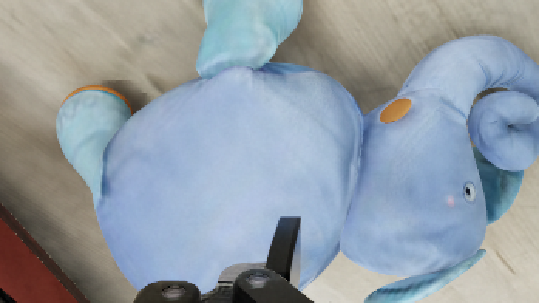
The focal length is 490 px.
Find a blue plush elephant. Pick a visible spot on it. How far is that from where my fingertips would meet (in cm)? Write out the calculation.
Where the fingertips would meet: pixel (425, 230), depth ~ 17.2 cm
Blue plush elephant: pixel (382, 201), depth ~ 22.5 cm
Ahead = object depth - fingertip depth = 22.5 - 17.2 = 5.3 cm
Right of the fingertips ~ -0.9 cm
Down from the fingertips ~ -0.9 cm
Distance = sqrt(ahead**2 + right**2 + down**2) = sqrt(5.3**2 + (-0.9)**2 + (-0.9)**2) = 5.5 cm
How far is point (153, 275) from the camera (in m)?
0.236
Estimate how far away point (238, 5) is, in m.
0.215
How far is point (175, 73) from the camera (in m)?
0.286
